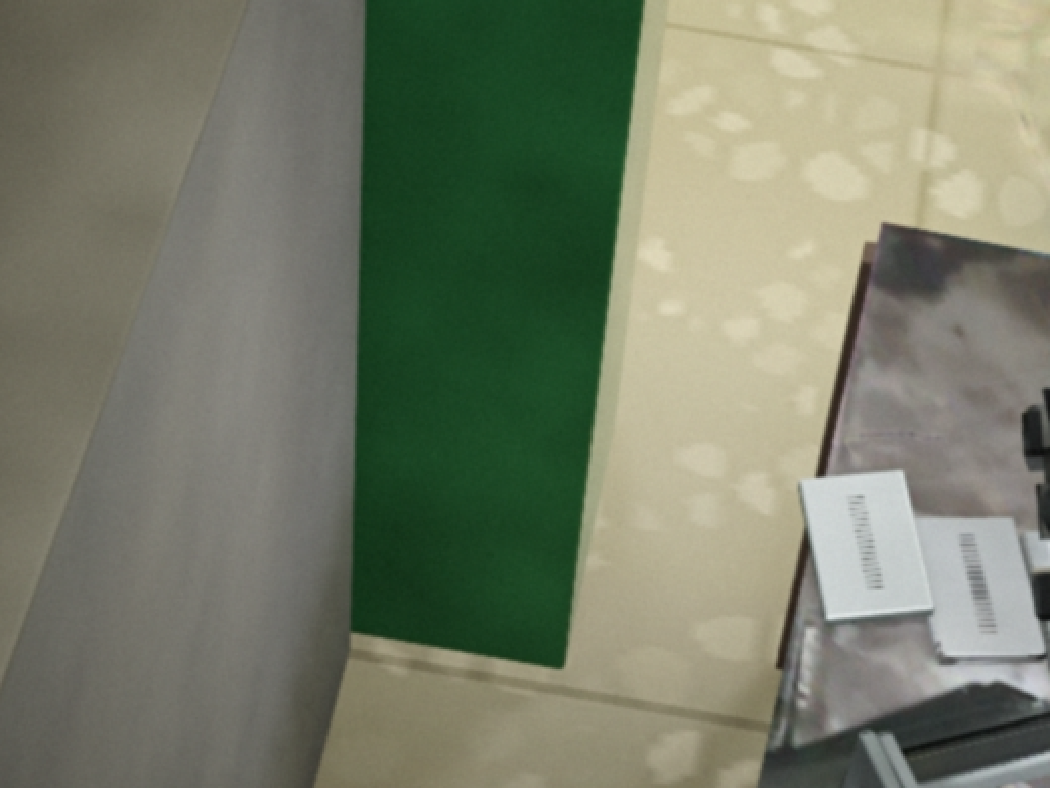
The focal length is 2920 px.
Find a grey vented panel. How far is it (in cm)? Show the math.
Pixel: (821, 508)
Opposite edges: (812, 558), (918, 537)
Span in pixels = sqrt((918 - 812)**2 + (558 - 537)**2) = 108 px
True span ~ 10.6 cm
Depth = focal length * true span / span in pixels = 2920 * 10.6 / 108 = 286.6 cm
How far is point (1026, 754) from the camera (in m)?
2.706
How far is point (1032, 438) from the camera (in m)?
2.520
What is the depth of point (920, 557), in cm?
281.6
